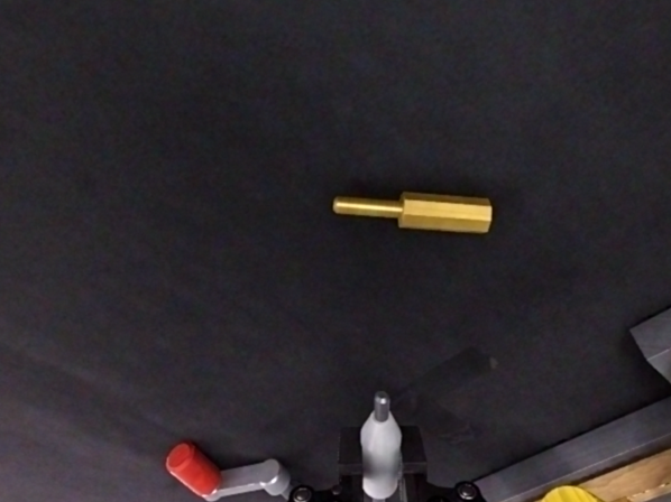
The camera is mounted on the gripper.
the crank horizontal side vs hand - Left.
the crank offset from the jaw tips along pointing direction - 2.1 in.
